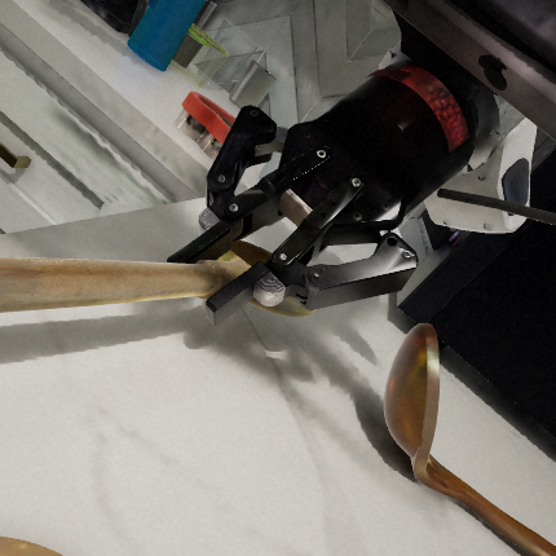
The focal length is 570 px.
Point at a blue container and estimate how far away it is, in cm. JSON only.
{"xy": [157, 36], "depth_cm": 83.7}
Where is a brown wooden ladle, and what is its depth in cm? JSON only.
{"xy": [401, 407], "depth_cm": 33.4}
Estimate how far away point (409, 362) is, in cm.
33.3
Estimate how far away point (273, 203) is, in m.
0.305
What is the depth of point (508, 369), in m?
0.592
